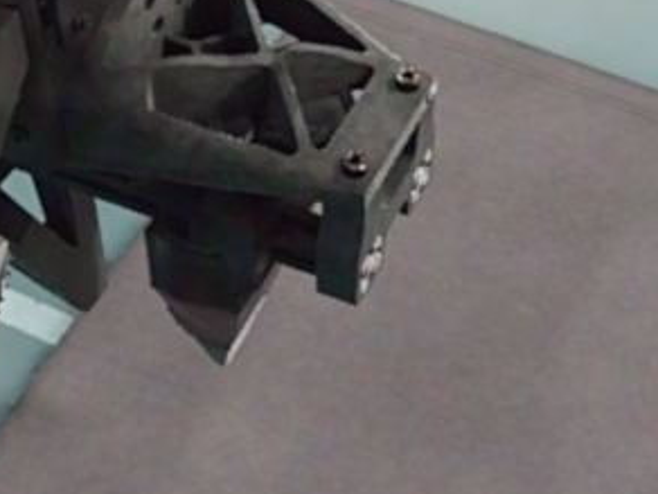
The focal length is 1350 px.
- Is the surface at (134, 206) more distant from the camera than 200 millimetres?
- Yes.
- Is the surface at (118, 461) more distant from the camera than 800 millimetres?
- No.
- Is the surface at (343, 310) more distant from the camera than 1000 millimetres?
- No.
- Is the surface at (59, 206) more distant from the camera than 900 millimetres?
- No.
- Is the surface at (386, 7) more distant from the camera than 390 millimetres?
- Yes.
- Is the surface at (652, 25) more distant from the camera than 330 millimetres?
- Yes.
- Depth estimate for the surface at (289, 104), please. Answer in mm.
- I'd estimate 285 millimetres.
- How far off is the surface at (652, 25) from the surface at (289, 104) in mm?
- Around 329 millimetres.
